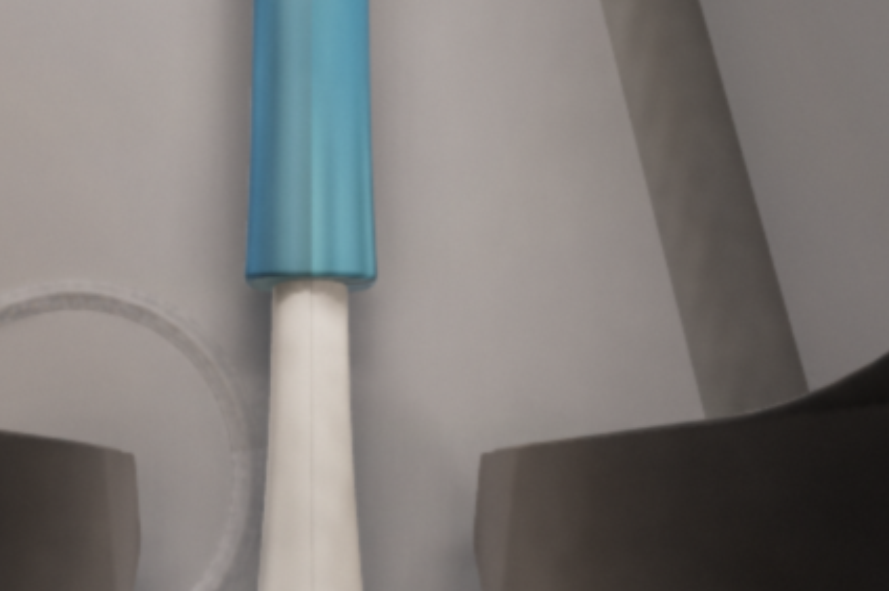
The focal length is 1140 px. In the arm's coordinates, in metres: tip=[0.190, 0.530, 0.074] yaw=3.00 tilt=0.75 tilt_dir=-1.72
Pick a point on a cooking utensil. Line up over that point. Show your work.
Cooking utensil: at (328, 99)
Where the gripper would land: (306, 494)
Gap right in the picture ≈ 0.001 m
Gap up in the picture ≈ 0.040 m
Picture right, in the arm's axes = (cos(yaw), sin(yaw)) = (cos(3.00), sin(3.00)) = (-0.990, 0.141)
Picture up, in the arm's axes = (-sin(yaw), cos(yaw)) = (-0.141, -0.990)
Move = gap right · picture right + gap up · picture up = 0.001 · (-0.990, 0.141) + 0.040 · (-0.141, -0.990) = (-0.007, -0.039) m
Target = tip + move = (0.190, 0.530) + (-0.007, -0.039) = (0.183, 0.491) m
Distance to move = √((-0.007)² + (-0.039)²) = 0.040 m
Lined up before moving (within 0.02 m)? 0.040 ≥ 0.02, so no
